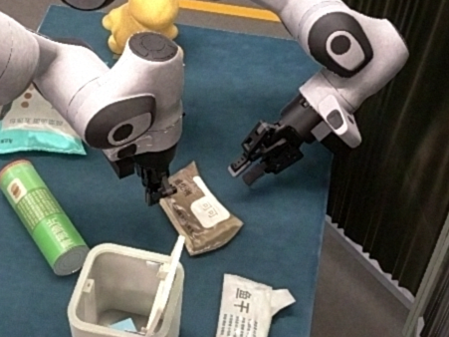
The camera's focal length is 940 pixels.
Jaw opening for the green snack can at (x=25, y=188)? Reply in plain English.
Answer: 0.06 metres, roughly.
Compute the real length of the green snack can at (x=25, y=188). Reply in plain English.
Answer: I'd say 0.21 metres.
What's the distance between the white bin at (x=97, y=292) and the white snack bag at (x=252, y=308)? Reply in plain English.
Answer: Best guess: 0.24 metres.
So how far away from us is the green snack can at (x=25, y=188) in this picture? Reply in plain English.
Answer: Around 1.55 metres.
